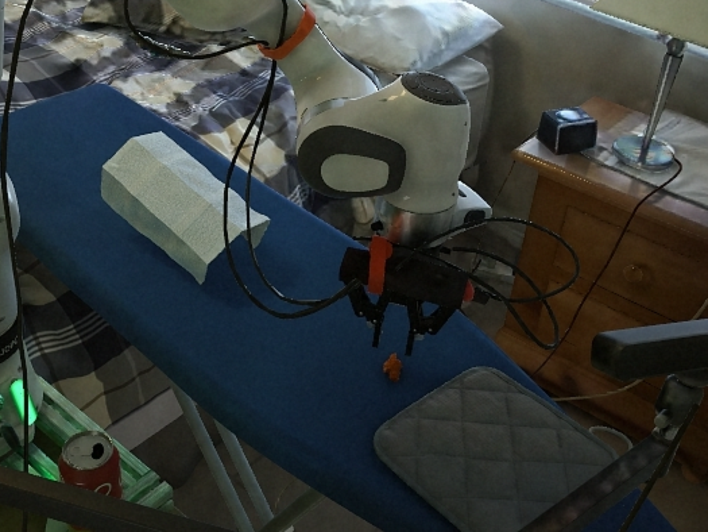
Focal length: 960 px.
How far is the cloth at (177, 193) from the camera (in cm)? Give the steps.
True size: about 12.8 cm
Opposite edges: (143, 234), (202, 166)
Apparent size = sqrt((202 - 143)^2 + (234 - 166)^2) = 90 px
Depth = focal length * true size / apparent size = 960 * 12.8 / 90 = 136.5 cm
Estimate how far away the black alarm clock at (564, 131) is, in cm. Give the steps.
True size: about 12.9 cm
Opposite edges: (536, 135), (597, 127)
Apparent size = sqrt((597 - 536)^2 + (135 - 127)^2) = 62 px
Depth = focal length * true size / apparent size = 960 * 12.9 / 62 = 199.7 cm
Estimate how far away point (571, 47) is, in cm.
251.8
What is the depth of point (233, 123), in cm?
208.1
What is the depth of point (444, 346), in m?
1.232
